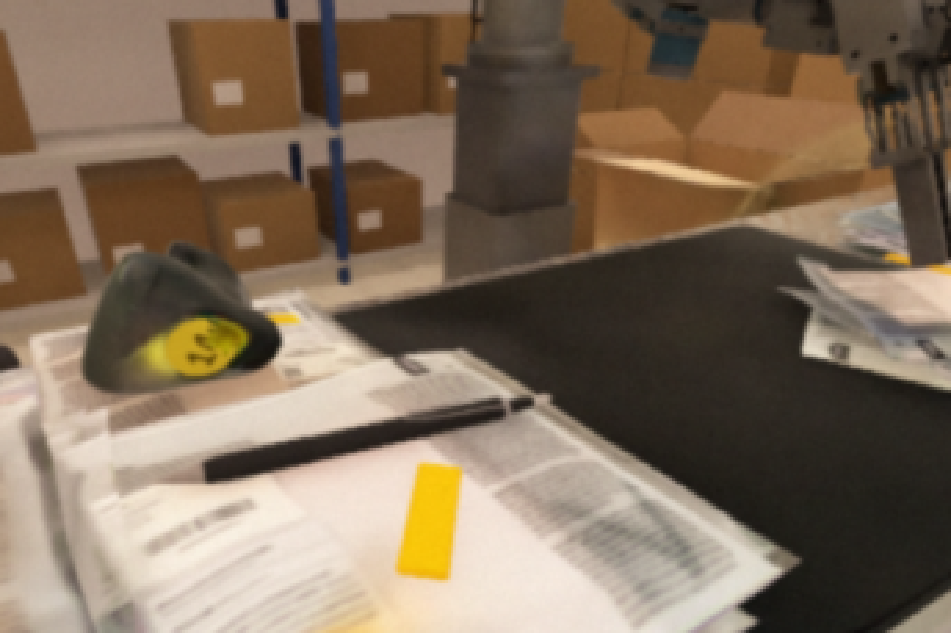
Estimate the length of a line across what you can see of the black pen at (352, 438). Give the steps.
Real size ~ 14.8 cm
Edges: (157, 483), (547, 395)
Size in the image = sqrt((547 - 157)**2 + (483 - 395)**2) = 400 px
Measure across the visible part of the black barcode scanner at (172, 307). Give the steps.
Real size ~ 6.1 cm
Edges: (162, 254), (187, 386)
Size in the image = sqrt((187 - 162)**2 + (386 - 254)**2) = 134 px
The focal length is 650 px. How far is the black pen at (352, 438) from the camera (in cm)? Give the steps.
Distance from the camera = focal length * real size / size in the image = 650 * 14.8 / 400 = 24.1 cm
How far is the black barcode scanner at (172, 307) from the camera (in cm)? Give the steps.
Distance from the camera = focal length * real size / size in the image = 650 * 6.1 / 134 = 29.6 cm
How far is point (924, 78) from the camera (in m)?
0.445
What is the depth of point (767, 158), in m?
1.212
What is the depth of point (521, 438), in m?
0.244
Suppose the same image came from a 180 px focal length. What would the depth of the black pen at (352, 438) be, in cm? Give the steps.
Distance from the camera = focal length * real size / size in the image = 180 * 14.8 / 400 = 6.7 cm
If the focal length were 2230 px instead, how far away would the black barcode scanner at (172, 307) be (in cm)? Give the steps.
Distance from the camera = focal length * real size / size in the image = 2230 * 6.1 / 134 = 101.5 cm
